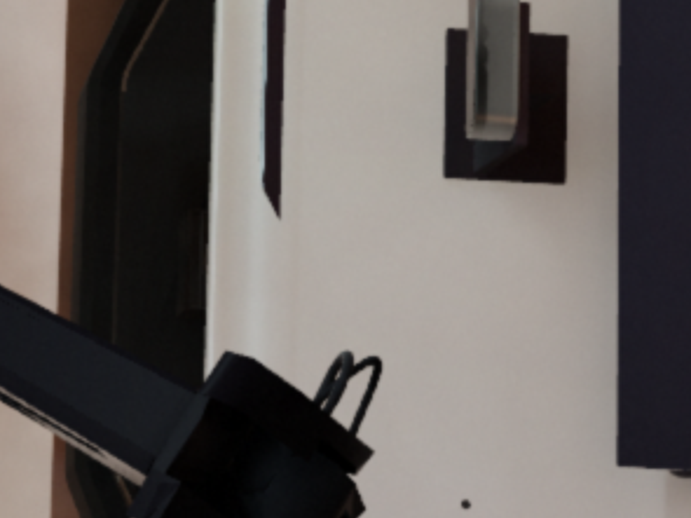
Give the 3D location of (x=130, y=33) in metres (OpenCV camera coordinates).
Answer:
(-0.151, -0.158, 2.674)

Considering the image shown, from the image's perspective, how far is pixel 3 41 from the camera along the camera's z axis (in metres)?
2.008

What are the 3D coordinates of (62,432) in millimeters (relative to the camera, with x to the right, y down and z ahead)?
(-119, 73, 1608)

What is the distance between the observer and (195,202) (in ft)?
8.655

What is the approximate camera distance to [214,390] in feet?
5.112

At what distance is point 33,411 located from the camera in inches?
63.53

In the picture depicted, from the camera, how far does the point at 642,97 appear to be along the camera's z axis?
201.5cm

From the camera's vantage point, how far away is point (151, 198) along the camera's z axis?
103.66 inches

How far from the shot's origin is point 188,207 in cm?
263.7

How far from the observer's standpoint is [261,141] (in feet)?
6.646

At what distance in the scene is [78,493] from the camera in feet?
8.698
